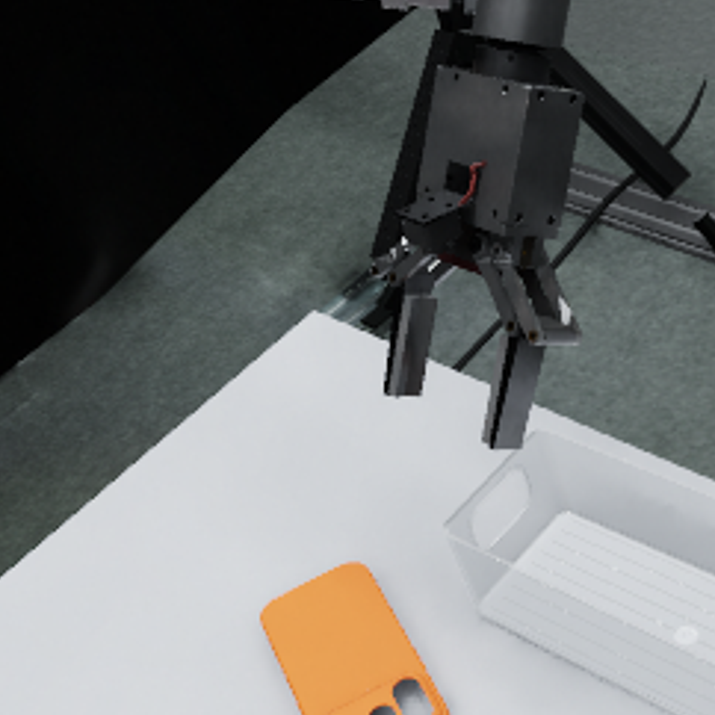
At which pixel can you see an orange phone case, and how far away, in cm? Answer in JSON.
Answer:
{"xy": [370, 648], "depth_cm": 97.6}

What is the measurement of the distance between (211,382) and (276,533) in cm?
125.3

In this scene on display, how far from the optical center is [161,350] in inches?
95.57

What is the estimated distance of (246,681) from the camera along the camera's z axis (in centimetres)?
100.2

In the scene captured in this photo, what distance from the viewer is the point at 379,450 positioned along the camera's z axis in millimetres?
1124

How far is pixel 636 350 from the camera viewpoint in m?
2.122

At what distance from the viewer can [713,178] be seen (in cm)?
235.3

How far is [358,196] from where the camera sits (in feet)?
8.492

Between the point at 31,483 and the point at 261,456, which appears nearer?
the point at 261,456

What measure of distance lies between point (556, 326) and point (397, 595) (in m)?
0.243

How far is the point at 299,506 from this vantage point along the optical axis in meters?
1.105

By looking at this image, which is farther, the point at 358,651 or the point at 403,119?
the point at 403,119

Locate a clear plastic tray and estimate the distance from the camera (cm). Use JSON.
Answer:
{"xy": [598, 595], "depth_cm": 96.5}

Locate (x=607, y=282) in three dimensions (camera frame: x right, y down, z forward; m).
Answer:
(0.346, -0.105, 2.245)

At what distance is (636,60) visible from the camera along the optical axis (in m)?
2.658

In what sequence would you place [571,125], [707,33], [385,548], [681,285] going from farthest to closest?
[707,33]
[681,285]
[385,548]
[571,125]

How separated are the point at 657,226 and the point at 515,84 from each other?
1.462 m

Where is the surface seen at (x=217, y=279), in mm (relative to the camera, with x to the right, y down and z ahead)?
(-218, -122, 2527)

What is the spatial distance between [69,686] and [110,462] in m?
1.232
